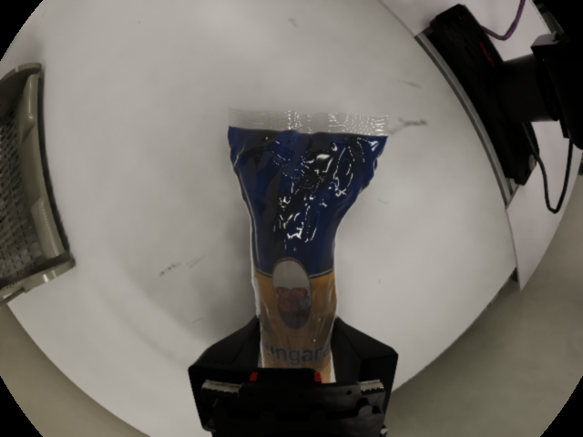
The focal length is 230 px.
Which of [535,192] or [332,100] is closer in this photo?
[332,100]

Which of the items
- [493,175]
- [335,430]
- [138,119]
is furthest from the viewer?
[493,175]

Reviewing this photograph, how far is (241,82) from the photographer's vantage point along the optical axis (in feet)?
0.466

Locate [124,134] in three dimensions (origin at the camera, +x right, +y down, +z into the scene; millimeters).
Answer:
(-134, -68, 140)

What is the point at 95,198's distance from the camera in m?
0.148

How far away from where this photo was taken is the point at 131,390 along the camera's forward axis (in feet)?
0.666

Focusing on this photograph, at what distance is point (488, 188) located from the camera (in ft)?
0.586

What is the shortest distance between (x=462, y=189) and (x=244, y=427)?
0.243m

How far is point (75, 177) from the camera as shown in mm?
141

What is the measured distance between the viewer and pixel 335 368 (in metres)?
0.133

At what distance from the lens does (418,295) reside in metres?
0.196

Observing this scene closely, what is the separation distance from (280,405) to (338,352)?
6.9 centimetres

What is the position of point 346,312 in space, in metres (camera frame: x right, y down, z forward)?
(0.050, 0.086, 0.191)

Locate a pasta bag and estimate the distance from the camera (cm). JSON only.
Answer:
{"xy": [311, 177], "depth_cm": 10.8}

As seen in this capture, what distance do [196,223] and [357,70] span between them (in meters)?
0.172

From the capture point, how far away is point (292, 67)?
0.468ft

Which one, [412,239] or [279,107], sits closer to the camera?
[279,107]

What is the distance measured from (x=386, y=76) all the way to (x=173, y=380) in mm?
381
